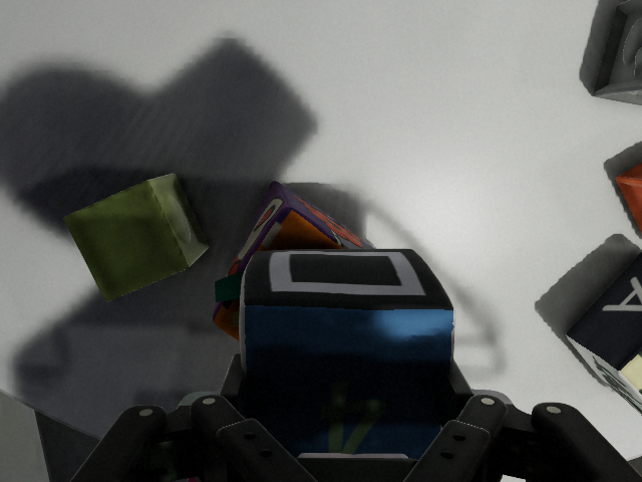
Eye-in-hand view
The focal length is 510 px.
| pixel (496, 130) z distance from camera | 32.7 cm |
| farthest of pixel (510, 195) and pixel (402, 343) | pixel (510, 195) |
| closest to lens, pixel (561, 141) or pixel (321, 229) | pixel (321, 229) |
| pixel (323, 405) vs pixel (547, 464) closest | pixel (547, 464) |
| 3D distance between pixel (323, 405) and pixel (321, 229) | 10.1 cm |
| real distance pixel (547, 464) to pixel (496, 130) | 22.6 cm |
